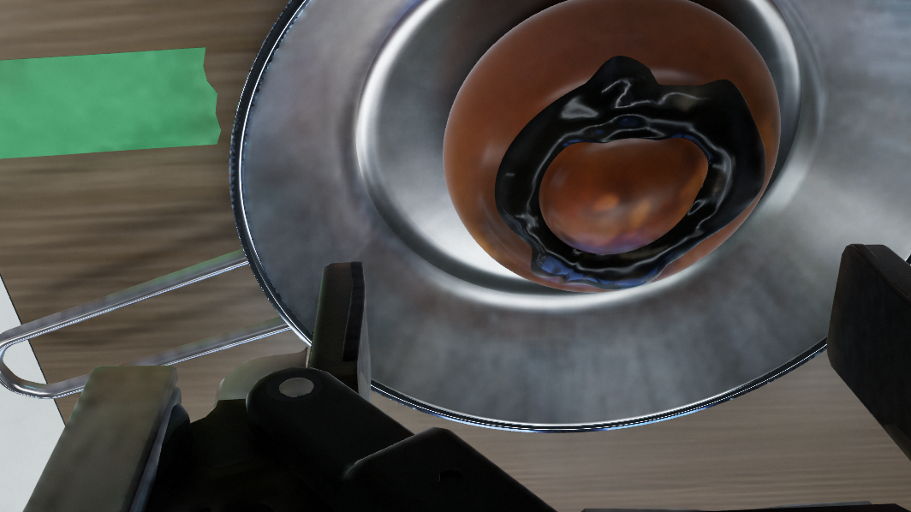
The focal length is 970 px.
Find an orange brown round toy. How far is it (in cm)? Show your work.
Position in the image: (651, 173)
Endpoints: (454, 208), (770, 72)
Size in the image = sqrt((770 - 454)^2 + (208 - 72)^2) = 344 px
True size ≈ 6.1 cm
Depth = focal length * true size / size in the image = 970 * 6.1 / 344 = 17.2 cm
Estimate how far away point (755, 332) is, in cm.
21.5
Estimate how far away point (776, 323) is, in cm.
21.2
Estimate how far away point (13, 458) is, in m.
1.41
